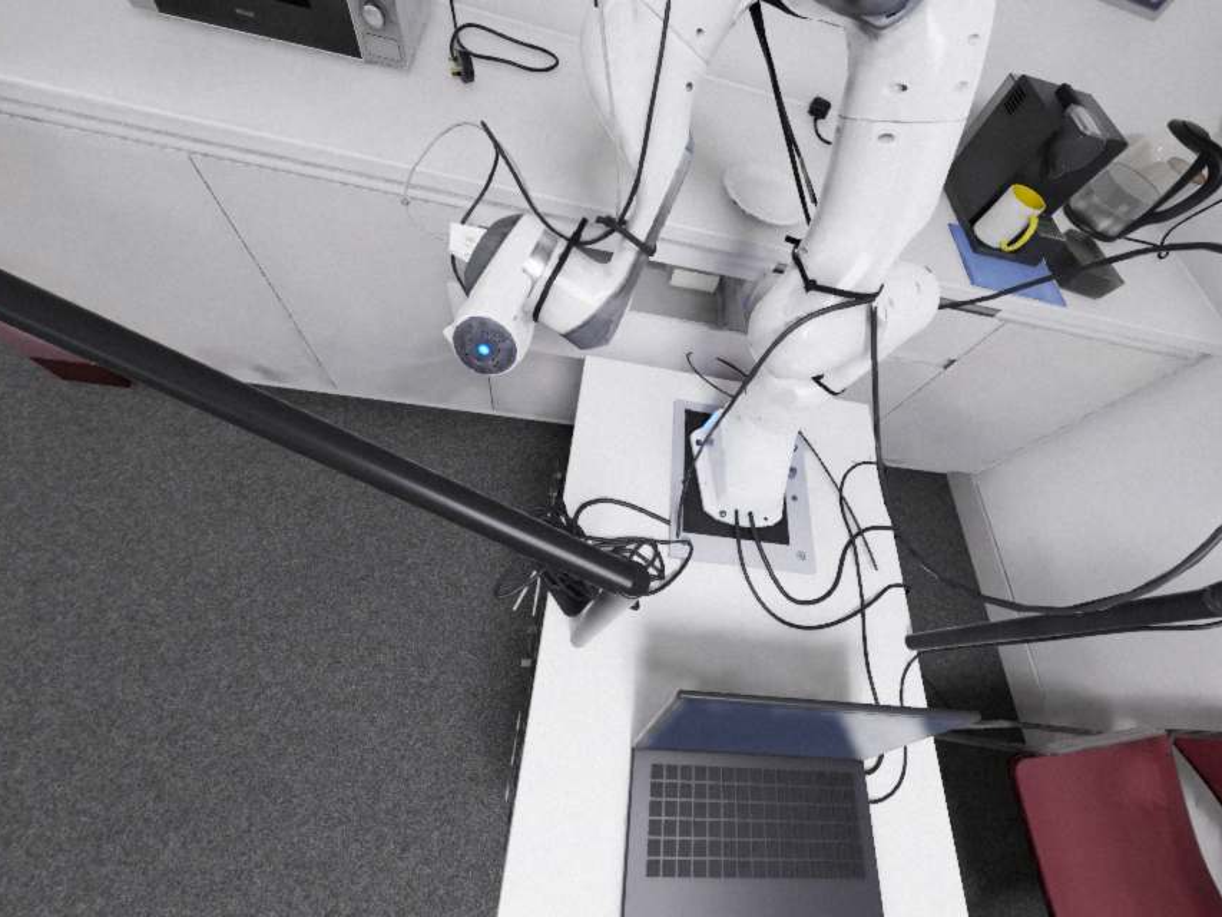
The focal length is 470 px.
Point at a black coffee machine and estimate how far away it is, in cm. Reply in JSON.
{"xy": [1063, 149], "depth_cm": 89.8}
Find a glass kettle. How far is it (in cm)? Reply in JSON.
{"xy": [1162, 165], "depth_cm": 109.4}
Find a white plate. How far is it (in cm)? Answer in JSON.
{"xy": [775, 205], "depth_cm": 97.2}
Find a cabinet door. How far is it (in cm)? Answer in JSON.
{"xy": [973, 401], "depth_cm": 138.6}
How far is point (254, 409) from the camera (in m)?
0.257
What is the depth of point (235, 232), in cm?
91.7
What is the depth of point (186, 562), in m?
1.229
